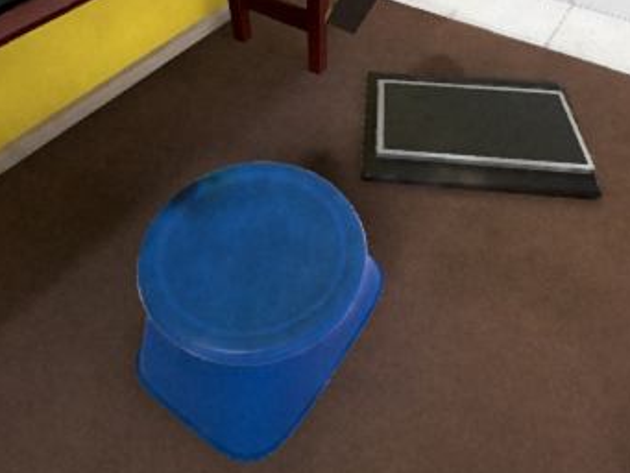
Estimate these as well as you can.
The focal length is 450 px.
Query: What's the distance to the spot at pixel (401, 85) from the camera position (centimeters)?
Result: That's 105.3 cm.
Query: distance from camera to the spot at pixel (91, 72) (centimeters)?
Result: Maybe 101.2 cm.
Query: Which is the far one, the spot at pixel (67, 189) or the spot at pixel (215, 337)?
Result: Probably the spot at pixel (67, 189).
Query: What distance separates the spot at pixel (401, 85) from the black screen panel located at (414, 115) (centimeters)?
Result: My estimate is 11.5 cm.
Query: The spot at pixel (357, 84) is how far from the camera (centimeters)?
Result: I'd estimate 108.4 cm.
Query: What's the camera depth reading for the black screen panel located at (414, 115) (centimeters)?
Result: Maybe 98.5 cm.
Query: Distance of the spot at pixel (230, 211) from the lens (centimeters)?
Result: Approximately 59.8 cm.
